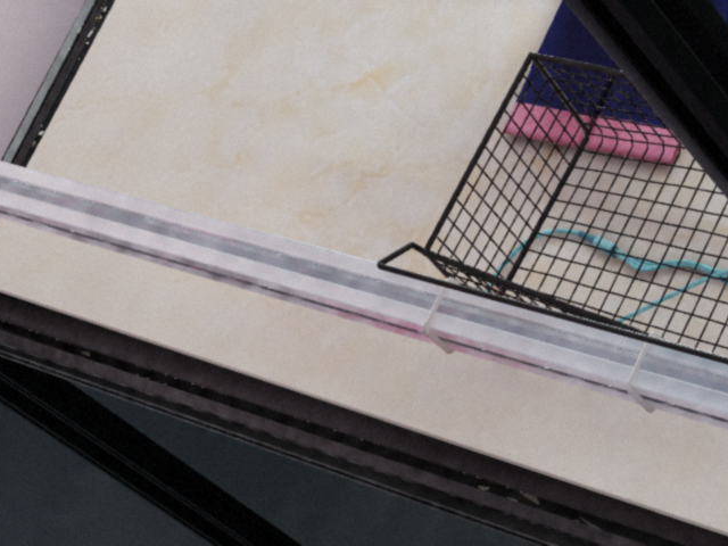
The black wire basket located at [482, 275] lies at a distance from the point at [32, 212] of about 0.34 meters.
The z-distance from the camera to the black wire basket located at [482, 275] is 1.44 meters.
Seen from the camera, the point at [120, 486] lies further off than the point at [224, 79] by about 0.87 meters.
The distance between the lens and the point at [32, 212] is 1.63 meters.
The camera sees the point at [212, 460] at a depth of 3.03 meters.
